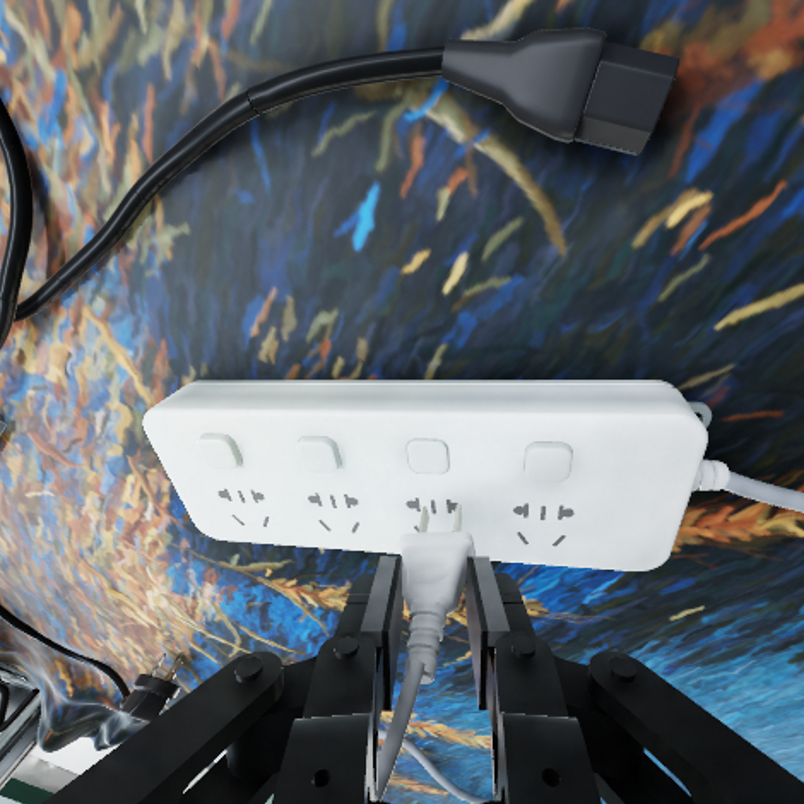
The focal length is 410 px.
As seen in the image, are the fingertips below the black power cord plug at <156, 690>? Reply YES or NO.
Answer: NO
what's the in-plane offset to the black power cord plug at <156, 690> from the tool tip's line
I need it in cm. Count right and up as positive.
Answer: (-20.8, -18.0)
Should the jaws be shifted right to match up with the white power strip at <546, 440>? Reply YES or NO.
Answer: YES
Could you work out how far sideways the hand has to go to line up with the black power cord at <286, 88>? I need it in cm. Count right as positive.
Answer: -3.9
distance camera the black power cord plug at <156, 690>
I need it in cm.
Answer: 31.2
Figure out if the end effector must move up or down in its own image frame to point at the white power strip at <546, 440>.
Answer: up
